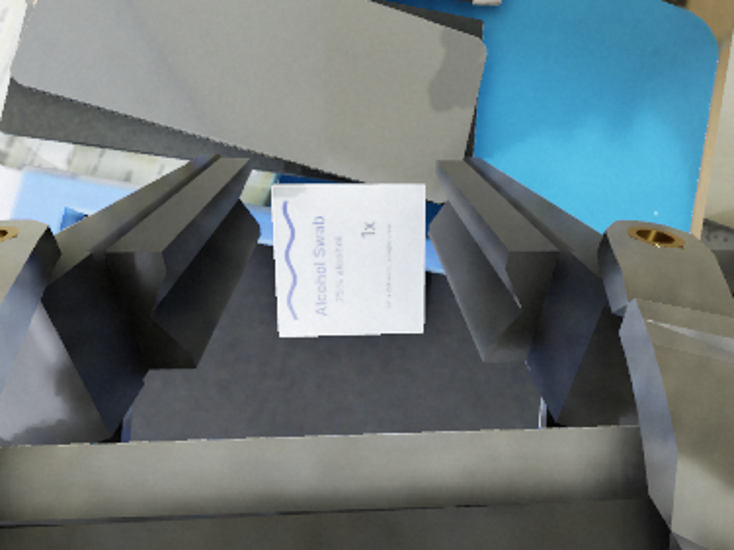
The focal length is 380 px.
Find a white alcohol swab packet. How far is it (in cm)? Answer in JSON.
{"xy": [367, 256], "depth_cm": 12.9}
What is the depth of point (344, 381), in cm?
13.4
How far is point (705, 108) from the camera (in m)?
0.17
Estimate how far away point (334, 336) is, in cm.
13.5
